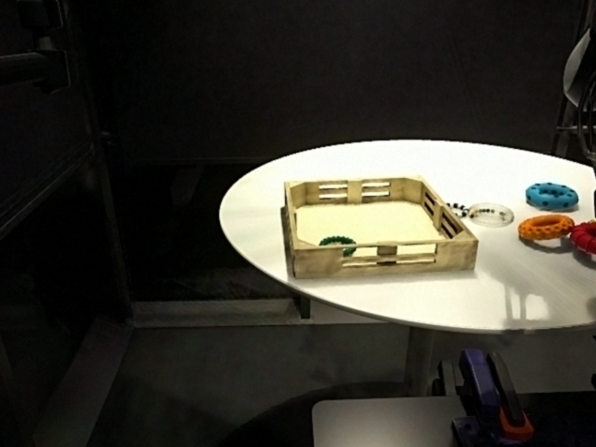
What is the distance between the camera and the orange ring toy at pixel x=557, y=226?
0.829 meters
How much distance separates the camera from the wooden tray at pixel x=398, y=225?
0.935 meters
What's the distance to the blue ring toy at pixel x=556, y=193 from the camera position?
1.031 meters
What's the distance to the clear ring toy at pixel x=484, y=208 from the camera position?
0.964 meters
